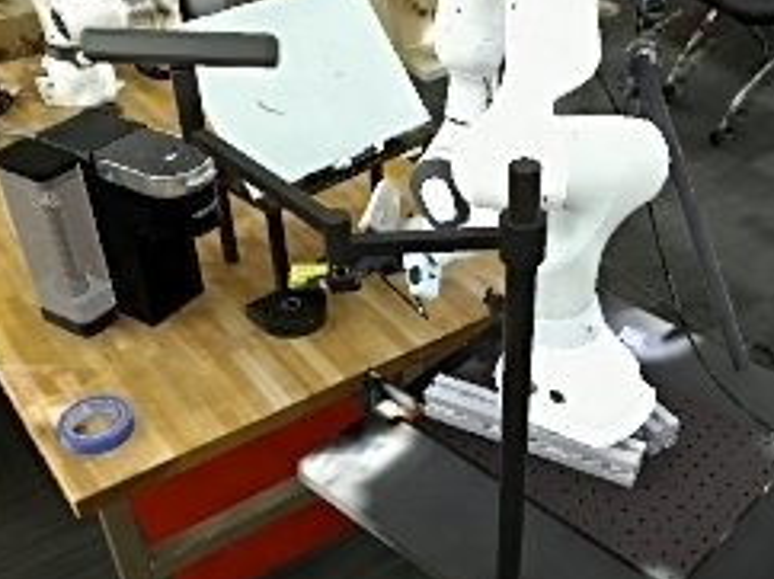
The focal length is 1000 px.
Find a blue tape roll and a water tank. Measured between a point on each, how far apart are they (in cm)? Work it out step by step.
Blue tape roll: pixel (68, 417), depth ≈ 146.9 cm
Water tank: pixel (55, 267), depth ≈ 157.4 cm
Gap in the image plane ≈ 23.4 cm
Depth gap = 157.4 − 146.9 = 10.5 cm
Straight-line distance = √(gap in the image plane² + depth gap²) = √(23.4² + 10.5²) = 25.6 cm
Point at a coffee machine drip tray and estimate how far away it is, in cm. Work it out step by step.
Pixel: (276, 308)
Edge pixels: (247, 311), (329, 311)
Size in the image = 329 − 247 = 82 px
Actual size ≈ 13.6 cm
Distance from the camera = focal length × actual size ÷ size in the image = 1000 × 13.6 ÷ 82 = 165.9 cm
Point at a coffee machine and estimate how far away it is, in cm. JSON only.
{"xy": [167, 187], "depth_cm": 147.5}
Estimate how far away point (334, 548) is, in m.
2.248
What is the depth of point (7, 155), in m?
1.508
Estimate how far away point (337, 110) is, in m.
1.740
